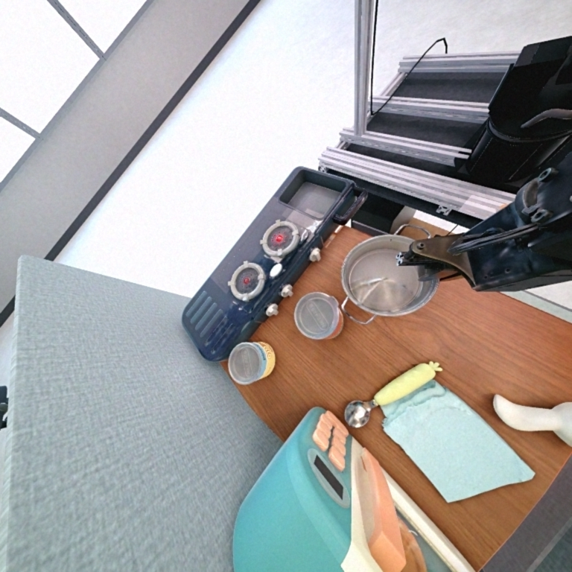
range to point x=361, y=278: 23.4 cm
camera-to-dark blue toy stove at pixel x=299, y=242 distance: 32.9 cm
measured distance the toy food at pixel x=564, y=428 to the blue cloth at pixel x=456, y=455: 10.2 cm
camera depth of the tomato can at pixel x=314, y=323: 24.5 cm
depth to the blue cloth at pixel x=456, y=455: 20.6 cm
